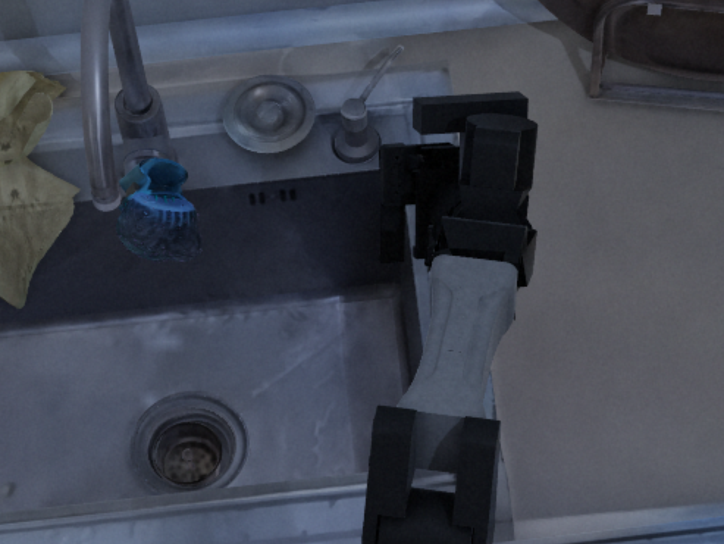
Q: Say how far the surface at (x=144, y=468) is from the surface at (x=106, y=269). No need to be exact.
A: 0.2 meters
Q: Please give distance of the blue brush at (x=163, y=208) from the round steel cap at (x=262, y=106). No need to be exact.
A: 0.2 meters
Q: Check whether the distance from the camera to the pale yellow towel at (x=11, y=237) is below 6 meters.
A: yes
